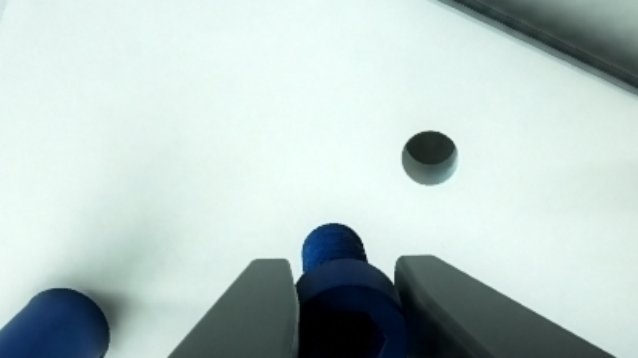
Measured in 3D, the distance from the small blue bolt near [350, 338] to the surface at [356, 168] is 0.059 metres.
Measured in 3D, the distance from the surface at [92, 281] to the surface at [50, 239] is 0.011 metres.
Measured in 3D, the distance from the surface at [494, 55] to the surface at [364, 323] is 0.065 metres.
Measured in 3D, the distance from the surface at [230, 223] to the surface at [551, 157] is 0.054 metres.
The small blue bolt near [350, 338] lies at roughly 0.105 metres from the camera.
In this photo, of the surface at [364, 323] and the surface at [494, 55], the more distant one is the surface at [494, 55].
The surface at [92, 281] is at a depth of 0.172 metres.
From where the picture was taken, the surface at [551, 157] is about 0.158 metres away.
